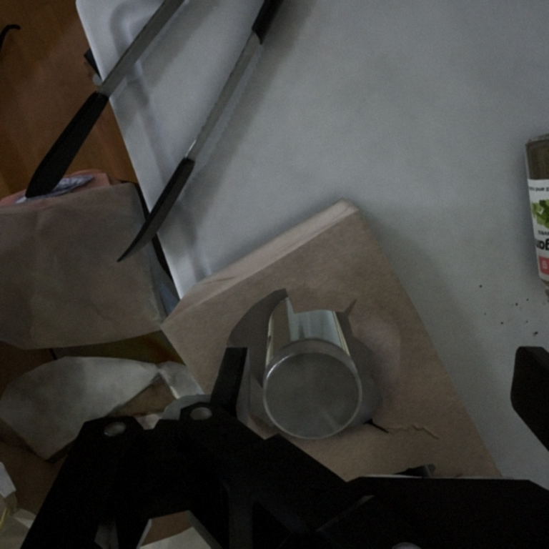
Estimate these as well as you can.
Q: How would you describe where the surface at (429, 21) is, relative to the fingers, on all three gripper axes?
[A] 1.8 inches to the left, 5.3 inches down and 5.6 inches forward
[B] 1.8 inches to the right, 5.3 inches up and 5.6 inches forward
[C] 1.8 inches to the right, 5.3 inches down and 5.6 inches forward
[D] 1.8 inches to the left, 5.3 inches up and 5.6 inches forward
A: B
Q: How would you describe where the surface at (525, 128) is, relative to the fingers, on all three gripper axes?
[A] 4.2 inches to the left, 3.1 inches down and 5.5 inches forward
[B] 4.2 inches to the right, 3.1 inches up and 5.5 inches forward
[C] 4.2 inches to the right, 3.1 inches down and 5.5 inches forward
[D] 4.2 inches to the left, 3.1 inches up and 5.5 inches forward
A: B
Q: How far should the hand move laterally to line up with the surface at (62, 294)?
[A] 9.3 inches to the left
[B] 9.3 inches to the right
A: A
Q: In the direction the gripper is pointing, how far off is the surface at (62, 294)?
[A] 10.3 inches
[B] 4.1 inches
[C] 2.6 inches
[D] 6.5 inches
A: A
